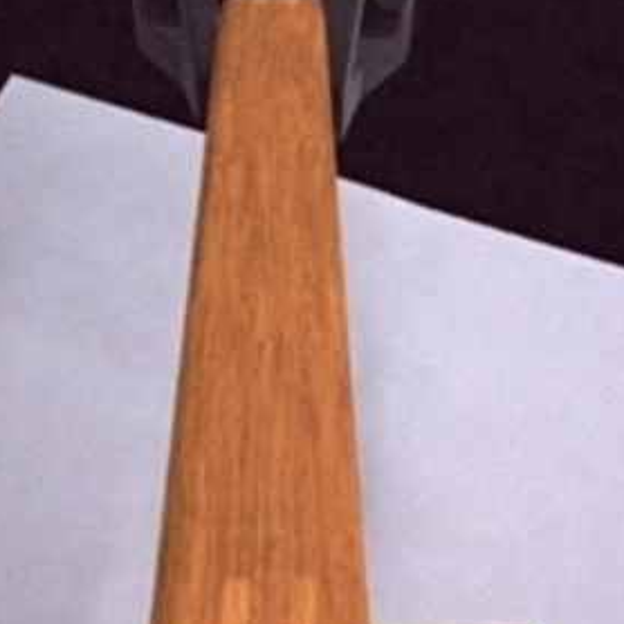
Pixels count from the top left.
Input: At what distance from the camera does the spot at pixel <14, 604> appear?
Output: 35.5 cm
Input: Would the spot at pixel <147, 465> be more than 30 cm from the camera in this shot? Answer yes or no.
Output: Yes
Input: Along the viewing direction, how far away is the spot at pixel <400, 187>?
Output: 175.4 cm
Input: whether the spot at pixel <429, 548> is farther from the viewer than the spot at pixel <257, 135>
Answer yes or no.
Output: Yes
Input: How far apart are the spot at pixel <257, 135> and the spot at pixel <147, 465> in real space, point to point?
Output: 23.9 cm
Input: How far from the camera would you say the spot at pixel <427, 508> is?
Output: 44.1 cm
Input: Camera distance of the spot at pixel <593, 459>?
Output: 49.6 cm
